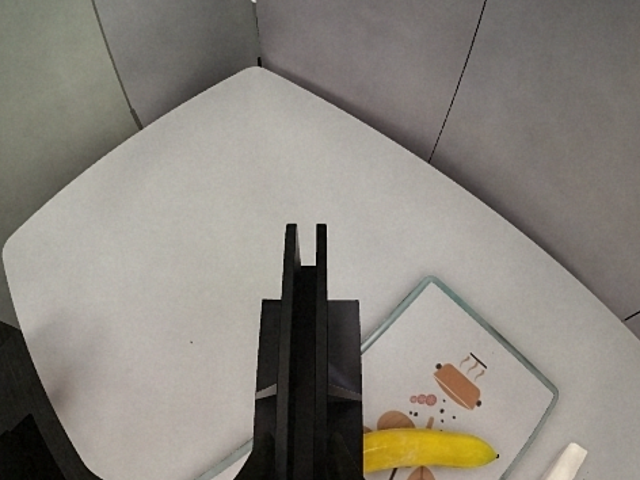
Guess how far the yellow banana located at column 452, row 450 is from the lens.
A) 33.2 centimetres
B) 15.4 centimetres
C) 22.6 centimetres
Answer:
C
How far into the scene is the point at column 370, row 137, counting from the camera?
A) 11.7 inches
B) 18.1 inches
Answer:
B
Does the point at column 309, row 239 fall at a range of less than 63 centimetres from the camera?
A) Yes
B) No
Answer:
A
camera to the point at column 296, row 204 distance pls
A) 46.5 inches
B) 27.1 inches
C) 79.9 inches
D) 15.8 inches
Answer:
D
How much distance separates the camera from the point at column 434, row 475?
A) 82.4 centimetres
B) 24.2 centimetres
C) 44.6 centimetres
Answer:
B
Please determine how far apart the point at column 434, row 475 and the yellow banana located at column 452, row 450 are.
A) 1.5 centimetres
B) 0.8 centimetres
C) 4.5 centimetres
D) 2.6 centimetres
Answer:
C
